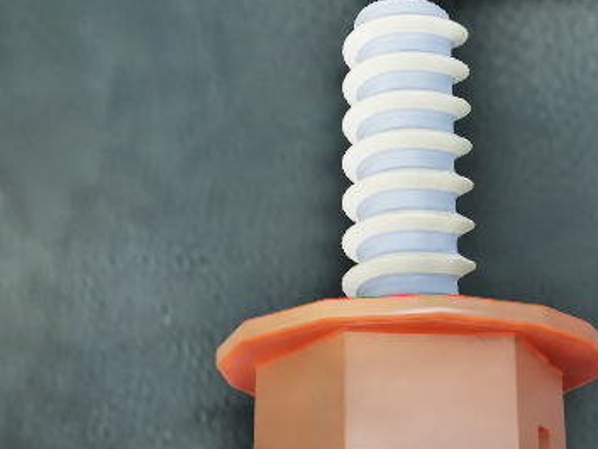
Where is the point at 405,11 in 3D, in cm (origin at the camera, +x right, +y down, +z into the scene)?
(1.0, -2.0, 11.8)

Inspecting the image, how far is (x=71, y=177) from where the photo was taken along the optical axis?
0.127 metres

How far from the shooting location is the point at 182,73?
127 mm

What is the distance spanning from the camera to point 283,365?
10.4cm

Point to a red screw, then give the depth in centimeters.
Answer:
(366,370), 9.6 centimeters

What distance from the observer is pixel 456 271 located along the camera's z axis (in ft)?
0.357

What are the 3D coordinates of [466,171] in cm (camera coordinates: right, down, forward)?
(1.7, -0.5, 12.6)

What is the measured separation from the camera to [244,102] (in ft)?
0.416

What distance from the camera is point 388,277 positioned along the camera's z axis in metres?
0.108

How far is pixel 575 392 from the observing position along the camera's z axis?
0.125m

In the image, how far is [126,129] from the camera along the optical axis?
0.417 ft
